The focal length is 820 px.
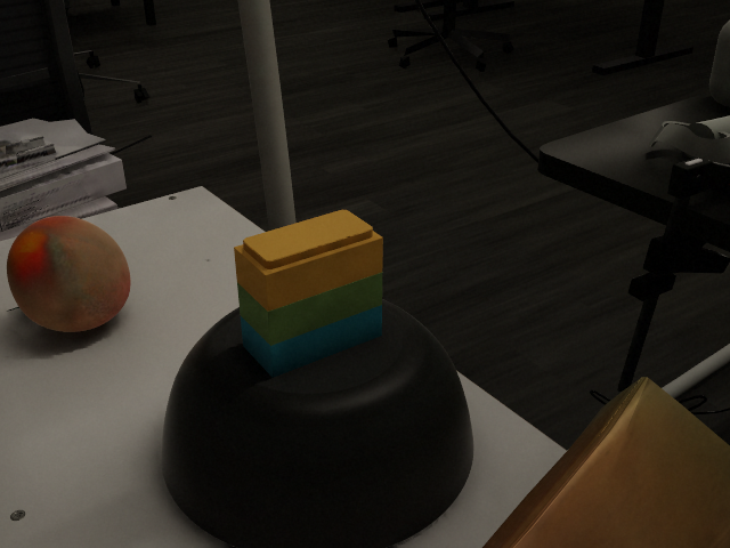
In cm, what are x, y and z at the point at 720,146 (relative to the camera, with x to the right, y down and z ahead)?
(31.1, -11.1, 72.4)

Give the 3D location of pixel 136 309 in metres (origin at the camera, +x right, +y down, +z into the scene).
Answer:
(-0.160, 0.025, 0.570)

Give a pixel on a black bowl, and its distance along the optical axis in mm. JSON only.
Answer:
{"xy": [381, 476], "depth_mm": 378}

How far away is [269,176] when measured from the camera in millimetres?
937

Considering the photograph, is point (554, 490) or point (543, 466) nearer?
point (554, 490)

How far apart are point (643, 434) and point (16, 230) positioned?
1.138m

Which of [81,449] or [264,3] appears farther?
[264,3]

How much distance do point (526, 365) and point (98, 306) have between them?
150.8 cm

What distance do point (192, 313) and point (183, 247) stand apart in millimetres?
99

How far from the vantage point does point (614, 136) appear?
82.6cm

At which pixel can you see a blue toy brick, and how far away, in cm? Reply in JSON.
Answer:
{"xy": [310, 345], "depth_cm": 39.8}

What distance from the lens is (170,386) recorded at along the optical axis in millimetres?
496

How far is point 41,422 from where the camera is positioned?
46.7 cm

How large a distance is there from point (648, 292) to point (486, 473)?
1.156ft

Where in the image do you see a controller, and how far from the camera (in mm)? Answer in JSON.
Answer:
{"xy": [700, 139], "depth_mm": 720}

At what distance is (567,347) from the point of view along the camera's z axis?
6.482 feet

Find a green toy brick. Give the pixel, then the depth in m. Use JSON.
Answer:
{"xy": [337, 305], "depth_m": 0.396}

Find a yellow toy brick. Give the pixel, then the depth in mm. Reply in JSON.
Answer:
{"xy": [324, 260], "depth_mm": 380}

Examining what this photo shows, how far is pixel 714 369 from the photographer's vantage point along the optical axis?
1.859 meters

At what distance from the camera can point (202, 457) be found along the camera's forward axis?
38.7 cm

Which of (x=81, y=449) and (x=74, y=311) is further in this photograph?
(x=74, y=311)

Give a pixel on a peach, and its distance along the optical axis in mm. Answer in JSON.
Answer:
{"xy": [63, 274], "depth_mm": 505}

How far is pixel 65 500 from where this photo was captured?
0.415m
